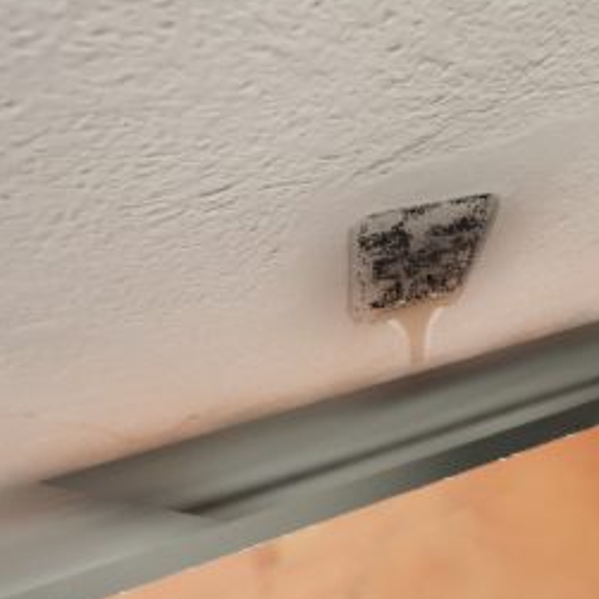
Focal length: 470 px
Point (440, 387) sits 20.5 inches from the camera.
distance from point (77, 476) to point (60, 480) is roughly 0.5 inches
The camera depth at point (404, 246) is 9.0 inches.
The camera sees point (60, 480) at a depth of 18.5 inches.
The depth of point (87, 492) exceeds that of point (497, 354) by 3.0 inches.
The depth of point (77, 476) is 18.5 inches.
